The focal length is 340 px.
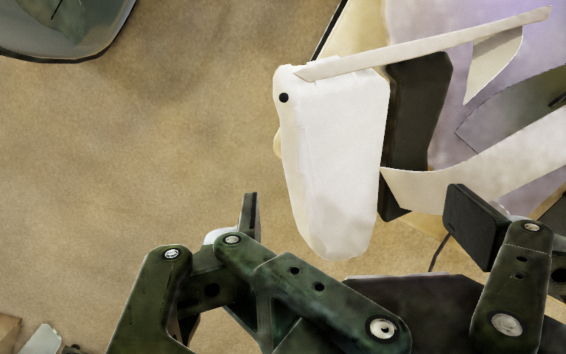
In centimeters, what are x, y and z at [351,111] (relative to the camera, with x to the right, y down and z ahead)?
(4.3, -4.1, 21.5)

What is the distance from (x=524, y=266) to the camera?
0.284ft

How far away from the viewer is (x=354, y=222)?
0.795 ft

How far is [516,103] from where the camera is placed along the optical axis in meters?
0.26

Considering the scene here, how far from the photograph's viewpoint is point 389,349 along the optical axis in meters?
0.07

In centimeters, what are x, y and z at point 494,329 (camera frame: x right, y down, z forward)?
(4.3, 3.1, 6.9)

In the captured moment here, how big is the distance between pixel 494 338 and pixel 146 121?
110.8cm

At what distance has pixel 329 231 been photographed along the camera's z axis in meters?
0.24

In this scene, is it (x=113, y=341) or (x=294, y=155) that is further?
(x=294, y=155)

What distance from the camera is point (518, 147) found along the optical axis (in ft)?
0.60

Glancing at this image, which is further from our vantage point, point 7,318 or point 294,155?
point 7,318

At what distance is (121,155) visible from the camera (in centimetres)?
109.3

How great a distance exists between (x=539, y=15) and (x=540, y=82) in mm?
70

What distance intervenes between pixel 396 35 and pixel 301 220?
0.16 meters

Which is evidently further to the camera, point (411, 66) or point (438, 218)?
point (438, 218)

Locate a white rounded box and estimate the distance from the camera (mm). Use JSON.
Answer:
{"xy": [346, 178], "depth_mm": 231}

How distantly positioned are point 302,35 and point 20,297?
1.39 m

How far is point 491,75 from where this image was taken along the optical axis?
23.3 cm
